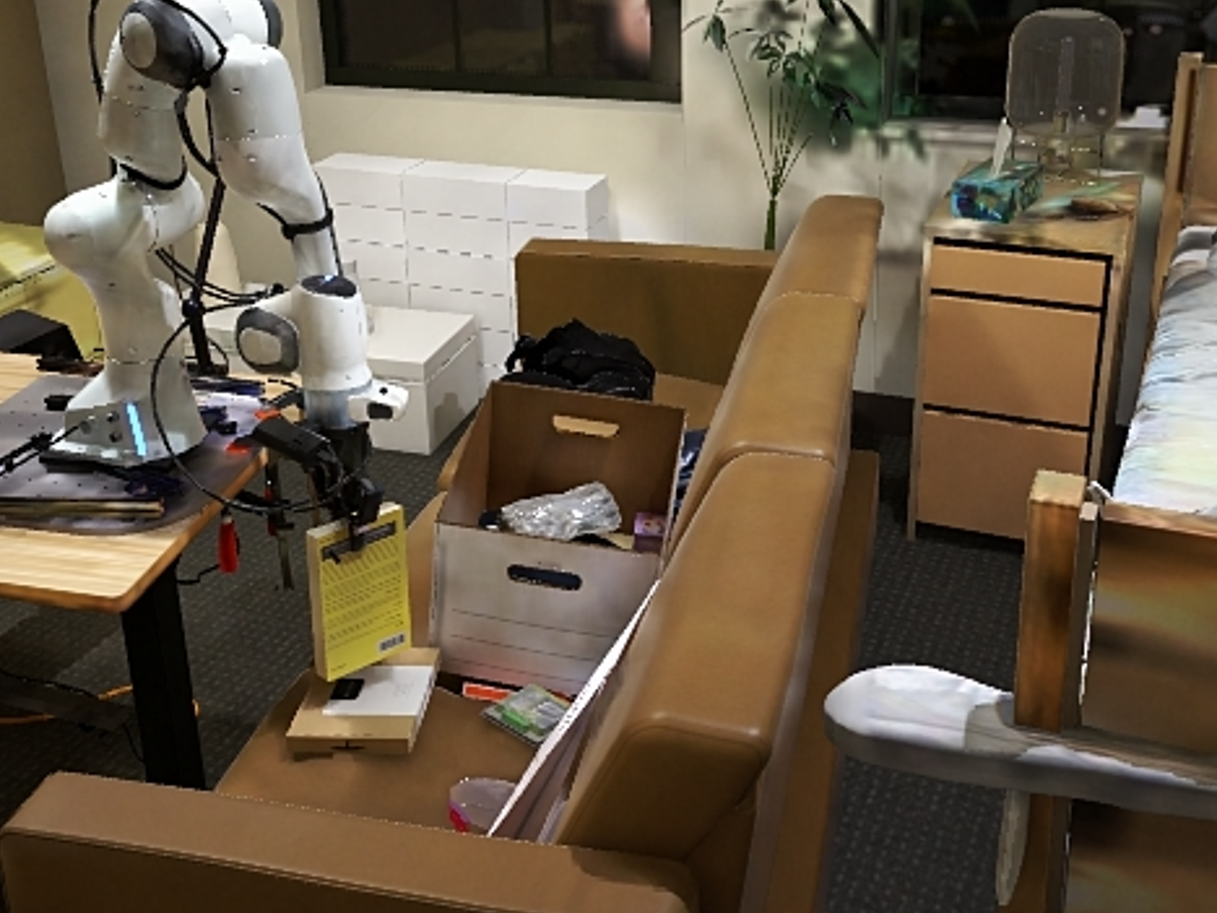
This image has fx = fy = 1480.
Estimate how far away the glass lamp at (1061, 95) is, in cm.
299.9
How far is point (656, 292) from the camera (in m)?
3.127
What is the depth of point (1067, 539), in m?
1.368
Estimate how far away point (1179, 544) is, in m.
1.349
